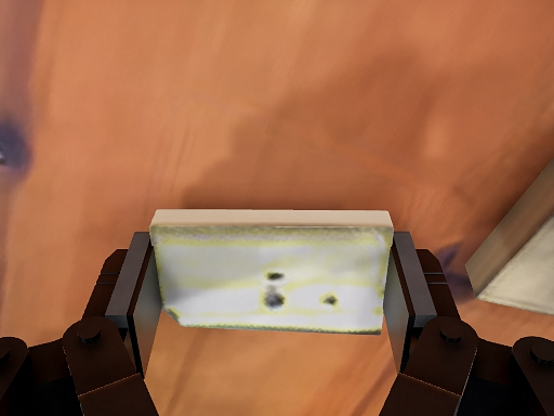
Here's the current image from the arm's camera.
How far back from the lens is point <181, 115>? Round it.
about 16 cm
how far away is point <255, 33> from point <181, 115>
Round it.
about 3 cm
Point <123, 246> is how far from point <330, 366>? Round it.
about 9 cm
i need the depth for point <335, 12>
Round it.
about 15 cm
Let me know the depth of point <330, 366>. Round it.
about 22 cm
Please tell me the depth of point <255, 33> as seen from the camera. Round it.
about 15 cm
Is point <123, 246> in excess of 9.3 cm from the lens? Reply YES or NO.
YES
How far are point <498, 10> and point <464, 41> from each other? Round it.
about 1 cm
